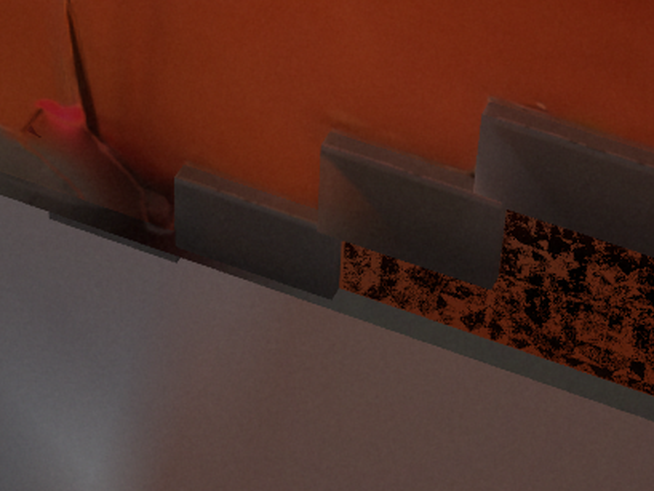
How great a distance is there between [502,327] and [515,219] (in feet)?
0.78

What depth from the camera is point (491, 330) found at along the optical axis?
12.660 ft

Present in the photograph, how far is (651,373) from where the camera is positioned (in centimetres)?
377.1

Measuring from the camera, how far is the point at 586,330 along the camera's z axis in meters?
3.77

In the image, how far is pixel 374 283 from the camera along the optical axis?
390.2 centimetres

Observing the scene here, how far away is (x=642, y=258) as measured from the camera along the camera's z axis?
3.62 m

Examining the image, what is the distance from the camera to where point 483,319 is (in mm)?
3849

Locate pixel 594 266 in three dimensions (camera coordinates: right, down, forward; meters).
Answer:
(0.405, 0.032, 3.670)

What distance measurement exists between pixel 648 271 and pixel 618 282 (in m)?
0.06

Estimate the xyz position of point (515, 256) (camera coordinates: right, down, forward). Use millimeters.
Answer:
(290, 17, 3727)

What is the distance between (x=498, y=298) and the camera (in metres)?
3.80

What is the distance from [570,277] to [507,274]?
0.11 meters

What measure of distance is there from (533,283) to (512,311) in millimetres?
79

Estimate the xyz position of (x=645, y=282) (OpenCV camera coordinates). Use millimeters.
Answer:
(479, 55, 3647)

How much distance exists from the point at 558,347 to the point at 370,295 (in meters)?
0.32

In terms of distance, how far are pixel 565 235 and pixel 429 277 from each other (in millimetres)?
278

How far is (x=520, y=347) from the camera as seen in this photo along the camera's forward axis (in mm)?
3858

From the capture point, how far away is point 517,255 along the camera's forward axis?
372.4 centimetres
